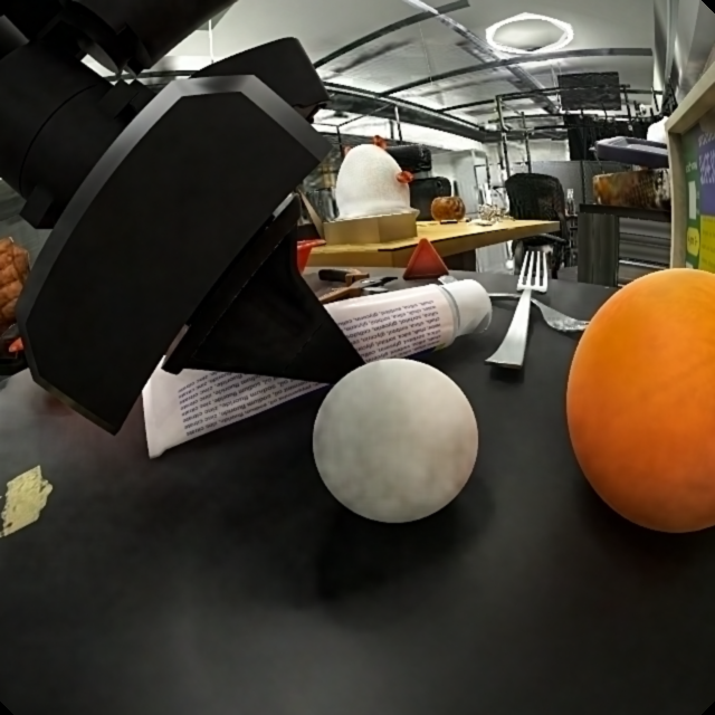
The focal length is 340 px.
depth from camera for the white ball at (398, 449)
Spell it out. sixty-two millimetres
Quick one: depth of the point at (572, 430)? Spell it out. sixty-five millimetres
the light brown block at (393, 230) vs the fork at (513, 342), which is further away the light brown block
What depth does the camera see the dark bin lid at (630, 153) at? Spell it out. two hundred twenty millimetres
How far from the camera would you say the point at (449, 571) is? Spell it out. sixty-five millimetres
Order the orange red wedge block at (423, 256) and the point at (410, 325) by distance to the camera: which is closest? the point at (410, 325)
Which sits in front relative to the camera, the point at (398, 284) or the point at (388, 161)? the point at (398, 284)
